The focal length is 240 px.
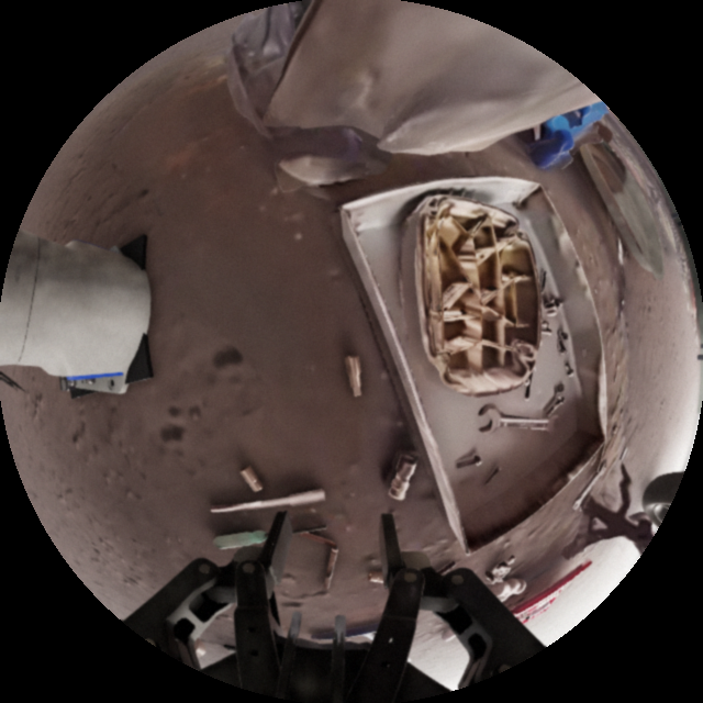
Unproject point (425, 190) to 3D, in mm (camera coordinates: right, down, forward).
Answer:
(65, -140, 174)

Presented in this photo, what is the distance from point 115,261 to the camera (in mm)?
159

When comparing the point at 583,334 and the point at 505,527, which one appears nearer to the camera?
the point at 505,527

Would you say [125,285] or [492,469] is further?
[492,469]

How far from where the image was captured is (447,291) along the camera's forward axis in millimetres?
215

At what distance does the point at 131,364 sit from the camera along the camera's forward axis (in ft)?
0.627

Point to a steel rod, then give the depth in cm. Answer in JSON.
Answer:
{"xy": [307, 495], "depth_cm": 20.1}

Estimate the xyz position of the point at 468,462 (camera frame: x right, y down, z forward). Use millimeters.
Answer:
(120, 114, 213)

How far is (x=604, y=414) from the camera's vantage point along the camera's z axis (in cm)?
18.2

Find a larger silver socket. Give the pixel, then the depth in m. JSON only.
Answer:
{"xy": [403, 465], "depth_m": 0.203}

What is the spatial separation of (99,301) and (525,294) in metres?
0.413

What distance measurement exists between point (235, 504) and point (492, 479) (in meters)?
0.285

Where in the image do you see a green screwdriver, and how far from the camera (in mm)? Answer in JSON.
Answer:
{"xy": [237, 539], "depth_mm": 191}

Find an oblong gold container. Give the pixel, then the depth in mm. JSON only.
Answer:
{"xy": [459, 269], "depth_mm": 189}

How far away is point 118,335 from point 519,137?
0.633 m

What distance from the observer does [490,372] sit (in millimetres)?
215

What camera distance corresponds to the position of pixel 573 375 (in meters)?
0.230

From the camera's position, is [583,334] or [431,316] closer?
[431,316]

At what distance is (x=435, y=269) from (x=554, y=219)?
7.15 inches

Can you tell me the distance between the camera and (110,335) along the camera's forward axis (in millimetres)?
152

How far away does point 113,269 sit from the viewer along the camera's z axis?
0.151 m
